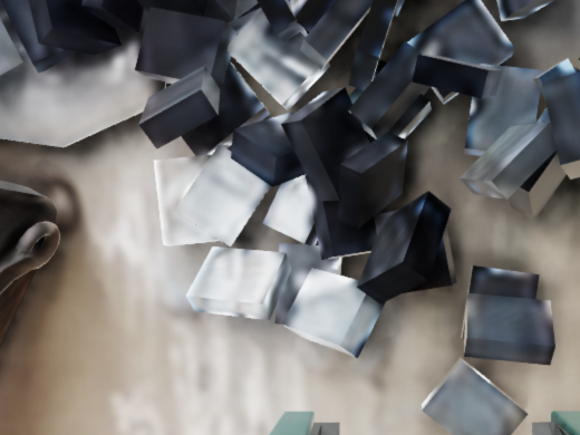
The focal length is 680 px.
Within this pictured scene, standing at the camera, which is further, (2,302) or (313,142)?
(2,302)

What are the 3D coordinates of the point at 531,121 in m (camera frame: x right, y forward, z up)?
(0.036, 0.100, 0.014)

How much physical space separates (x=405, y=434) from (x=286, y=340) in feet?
0.082

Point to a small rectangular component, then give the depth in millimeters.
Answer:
(479, 408), 100 millimeters

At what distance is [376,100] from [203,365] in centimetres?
5.2

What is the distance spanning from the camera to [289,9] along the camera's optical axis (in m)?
0.101

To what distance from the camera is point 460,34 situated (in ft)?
0.341

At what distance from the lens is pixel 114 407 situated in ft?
0.384

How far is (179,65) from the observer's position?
0.108 metres

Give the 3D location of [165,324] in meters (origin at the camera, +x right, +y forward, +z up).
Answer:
(-0.021, 0.116, -0.018)

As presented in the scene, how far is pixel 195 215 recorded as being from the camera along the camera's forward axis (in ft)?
0.353

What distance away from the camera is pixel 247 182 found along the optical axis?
109 mm

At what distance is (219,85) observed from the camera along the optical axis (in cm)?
10.9

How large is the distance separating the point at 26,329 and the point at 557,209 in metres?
0.092

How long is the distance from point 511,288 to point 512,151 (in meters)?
0.023

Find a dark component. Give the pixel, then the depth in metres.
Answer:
[578, 126], 0.073 metres

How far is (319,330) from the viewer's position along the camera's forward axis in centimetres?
9.7
